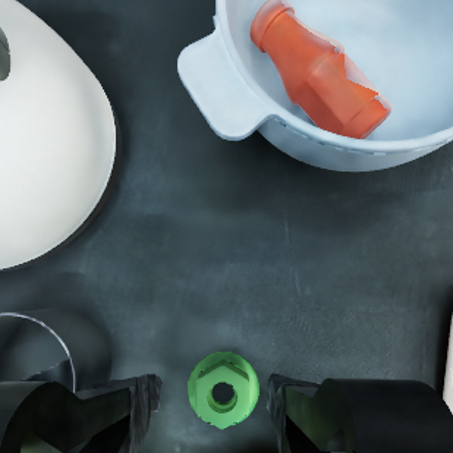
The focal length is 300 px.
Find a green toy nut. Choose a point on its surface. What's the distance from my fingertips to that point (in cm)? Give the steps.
Where the fingertips would meet: pixel (213, 390), depth: about 12.7 cm
Green toy nut: pixel (238, 376), depth: about 13.1 cm
Forward = object depth - fingertip depth = 13.1 - 12.7 = 0.4 cm
Right of the fingertips: about 1.0 cm
Down from the fingertips: about -0.5 cm
Straight-line distance = sqrt(forward^2 + right^2 + down^2) = sqrt(0.4^2 + 1.0^2 + (-0.5)^2) = 1.2 cm
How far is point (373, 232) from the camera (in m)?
0.153
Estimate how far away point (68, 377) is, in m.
0.109
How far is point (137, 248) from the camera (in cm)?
15.1
